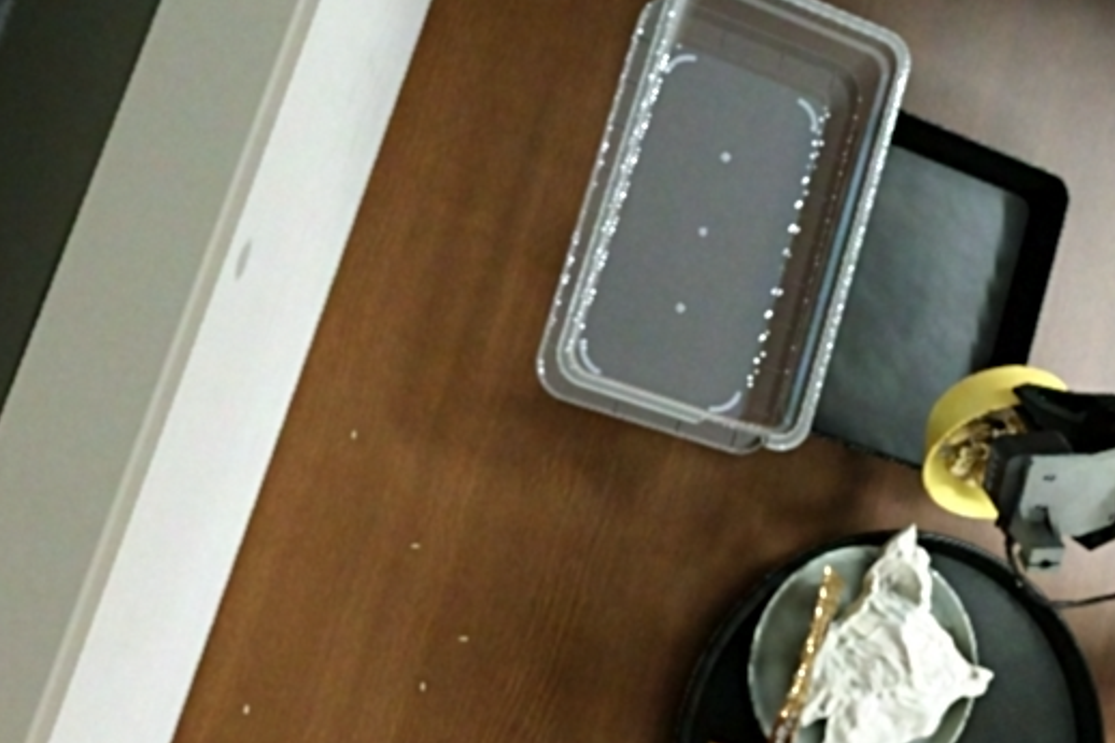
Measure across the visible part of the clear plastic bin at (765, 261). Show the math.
Real size ≈ 17.9 cm
Edge pixels: (615, 163), (860, 239)
Size in the image = √((860 - 615)² + (239 - 163)²) = 257 px
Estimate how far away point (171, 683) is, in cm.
64.9
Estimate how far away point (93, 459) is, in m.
0.377
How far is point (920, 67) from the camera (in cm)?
89.5
